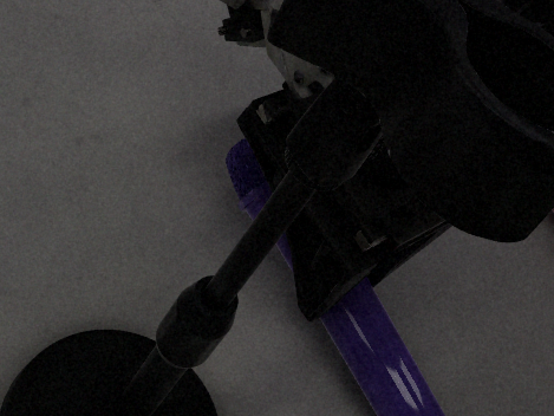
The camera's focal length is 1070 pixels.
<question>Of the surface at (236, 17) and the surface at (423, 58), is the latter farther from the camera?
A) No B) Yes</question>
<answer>A</answer>
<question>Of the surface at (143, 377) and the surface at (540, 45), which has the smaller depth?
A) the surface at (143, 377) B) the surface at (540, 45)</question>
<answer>B</answer>
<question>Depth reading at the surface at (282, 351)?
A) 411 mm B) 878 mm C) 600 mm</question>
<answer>C</answer>
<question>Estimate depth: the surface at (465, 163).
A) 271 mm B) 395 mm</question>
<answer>A</answer>
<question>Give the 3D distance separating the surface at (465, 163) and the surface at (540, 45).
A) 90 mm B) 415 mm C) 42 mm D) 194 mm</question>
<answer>C</answer>
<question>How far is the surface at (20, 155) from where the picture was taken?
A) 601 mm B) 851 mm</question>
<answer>A</answer>
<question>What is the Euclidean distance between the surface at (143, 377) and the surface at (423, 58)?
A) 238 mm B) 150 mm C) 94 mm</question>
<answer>A</answer>
